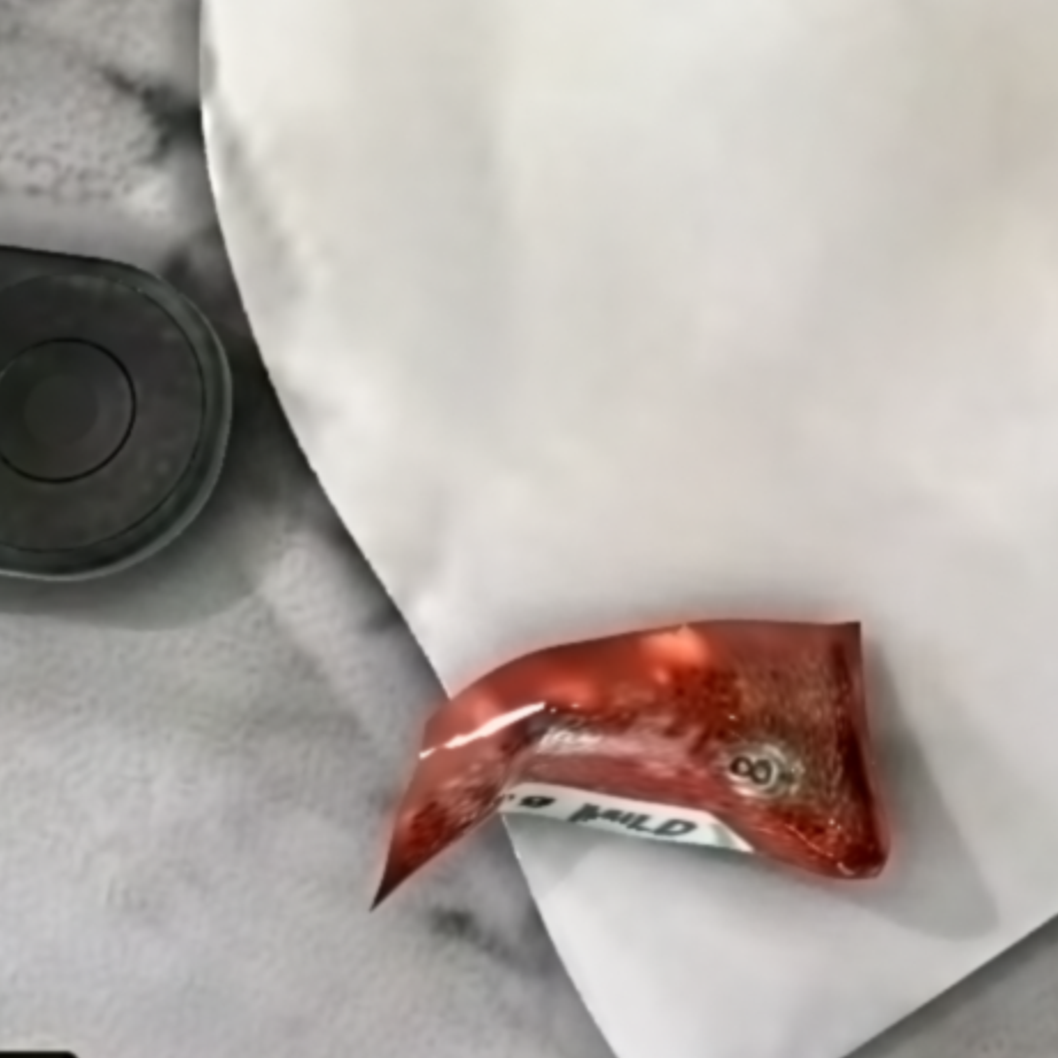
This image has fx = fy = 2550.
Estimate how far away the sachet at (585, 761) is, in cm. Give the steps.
True size ≈ 4.9 cm
Opposite edges: (413, 773), (871, 743)
Size in pixels = √((871 - 413)² + (773 - 743)²) = 459 px
Distance from the camera = focal length · true size / size in pixels = 2550 · 4.9 / 459 = 27.2 cm
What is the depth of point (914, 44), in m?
0.312
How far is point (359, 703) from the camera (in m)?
0.296
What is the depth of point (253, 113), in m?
0.306
